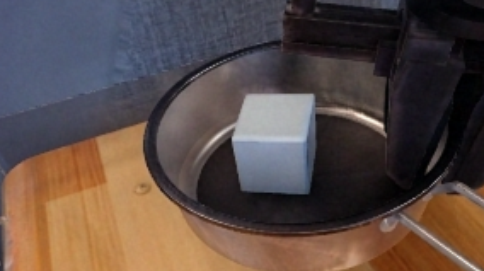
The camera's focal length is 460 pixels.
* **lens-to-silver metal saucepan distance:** 0.170 m
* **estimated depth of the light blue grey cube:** 0.137 m
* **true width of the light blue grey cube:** 0.027 m
